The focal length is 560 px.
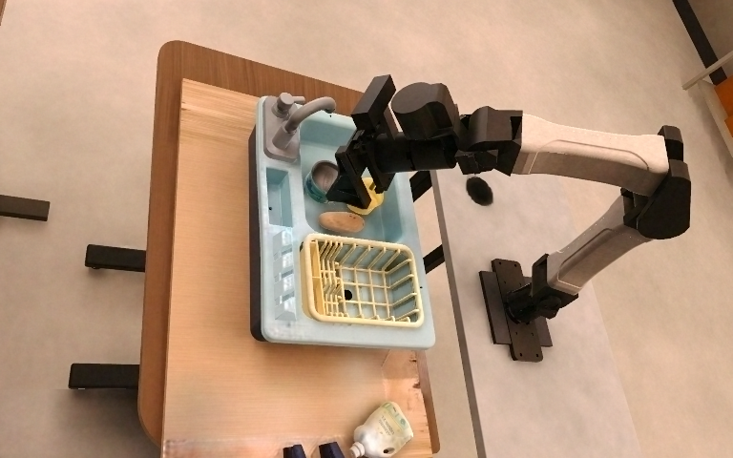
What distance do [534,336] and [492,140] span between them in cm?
49.7

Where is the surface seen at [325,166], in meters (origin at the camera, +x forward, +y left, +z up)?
(0.912, 0.066, 0.101)

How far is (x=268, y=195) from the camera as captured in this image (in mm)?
844

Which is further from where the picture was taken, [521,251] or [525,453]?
[521,251]

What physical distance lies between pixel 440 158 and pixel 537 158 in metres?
0.12

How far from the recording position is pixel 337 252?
2.706 ft

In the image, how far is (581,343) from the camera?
1123 millimetres

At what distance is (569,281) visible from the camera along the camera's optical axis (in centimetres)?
91.3

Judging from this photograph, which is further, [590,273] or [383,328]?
[590,273]

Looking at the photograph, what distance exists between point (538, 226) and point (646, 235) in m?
0.46

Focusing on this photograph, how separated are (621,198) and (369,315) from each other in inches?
15.84

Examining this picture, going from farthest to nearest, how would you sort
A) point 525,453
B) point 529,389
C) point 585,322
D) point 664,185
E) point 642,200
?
point 585,322, point 529,389, point 525,453, point 642,200, point 664,185

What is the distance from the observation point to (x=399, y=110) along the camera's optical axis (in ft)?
2.29

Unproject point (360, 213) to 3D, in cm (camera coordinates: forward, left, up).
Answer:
(92.7, 1.0, 2.6)

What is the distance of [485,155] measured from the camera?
70.4 cm

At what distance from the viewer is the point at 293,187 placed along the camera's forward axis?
82.5 cm

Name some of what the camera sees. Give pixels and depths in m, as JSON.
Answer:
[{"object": "yellow dish rack", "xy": [310, 291], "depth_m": 0.751}, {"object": "white detergent bottle", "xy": [391, 422], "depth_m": 0.792}, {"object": "brown potato", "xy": [327, 218], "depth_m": 0.865}, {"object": "tuna can", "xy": [313, 192], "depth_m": 0.889}]

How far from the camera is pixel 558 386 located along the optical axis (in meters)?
1.04
